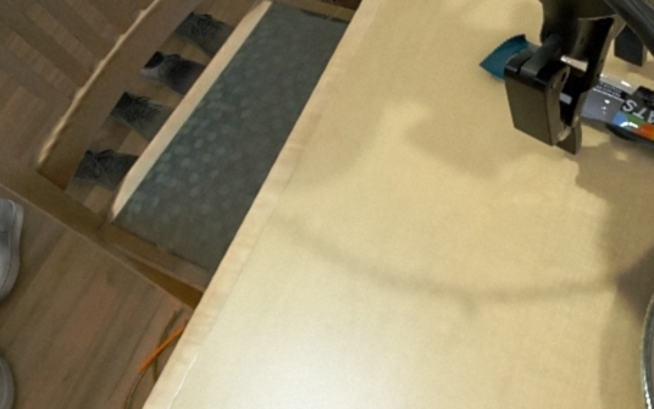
I want to know how far the point at (133, 296) is from the camera.
=> By my estimate, the point at (133, 296) is 148.7 cm from the camera.
Between the chair at (214, 149) and the point at (604, 361), what's closest to the camera?
=> Of the point at (604, 361) and the chair at (214, 149), the one nearer the lens is the point at (604, 361).
the depth at the point at (28, 221)?
=> The depth of the point at (28, 221) is 167.7 cm.
Depth of the point at (638, 50) from the viewer?
=> The distance from the camera to the point at (638, 50) comes out to 43.2 cm.
Looking at this photo, is the point at (0, 329) farther from the camera than the point at (647, 137)?
=> yes
The point at (270, 287) is how far from the camera?
=> Along the camera's viewing axis, the point at (270, 287) is 48.2 cm out.
What distance is there between the chair at (214, 149) and the point at (638, 50)?
=> A straight line from the chair at (214, 149) to the point at (638, 50) would be 62.2 cm long.
